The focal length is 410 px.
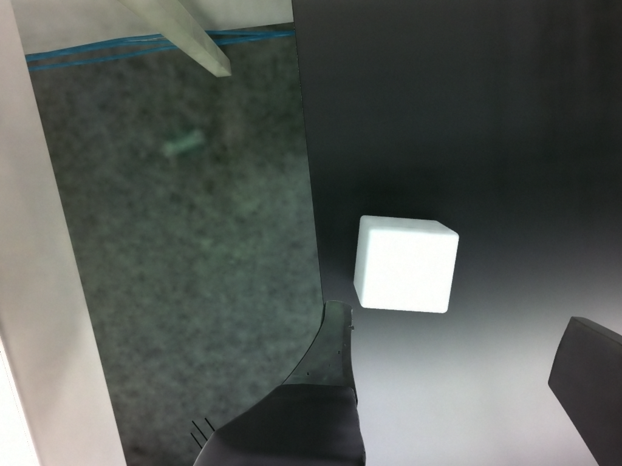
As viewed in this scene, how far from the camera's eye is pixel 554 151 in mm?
173

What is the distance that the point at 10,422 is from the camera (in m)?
0.09

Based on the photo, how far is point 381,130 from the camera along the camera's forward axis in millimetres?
170

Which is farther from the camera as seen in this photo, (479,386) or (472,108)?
(479,386)

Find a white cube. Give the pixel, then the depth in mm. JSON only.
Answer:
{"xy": [405, 267], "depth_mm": 154}

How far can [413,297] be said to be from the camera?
6.17 inches

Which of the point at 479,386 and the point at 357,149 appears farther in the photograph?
the point at 479,386

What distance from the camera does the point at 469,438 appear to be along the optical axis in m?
0.20

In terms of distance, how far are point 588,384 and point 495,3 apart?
5.49 inches

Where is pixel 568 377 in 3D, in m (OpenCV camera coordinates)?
(0.072, 0.041, 0.116)

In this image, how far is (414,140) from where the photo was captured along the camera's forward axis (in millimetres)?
171

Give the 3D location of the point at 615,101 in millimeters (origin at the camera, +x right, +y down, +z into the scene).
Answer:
(125, -54, 169)

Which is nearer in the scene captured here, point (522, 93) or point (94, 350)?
point (94, 350)

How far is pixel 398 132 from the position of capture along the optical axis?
0.559ft

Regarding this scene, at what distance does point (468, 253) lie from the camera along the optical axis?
18.2cm

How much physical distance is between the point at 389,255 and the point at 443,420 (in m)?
0.10

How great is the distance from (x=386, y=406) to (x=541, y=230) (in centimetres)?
10.8

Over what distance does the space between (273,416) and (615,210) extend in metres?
0.18
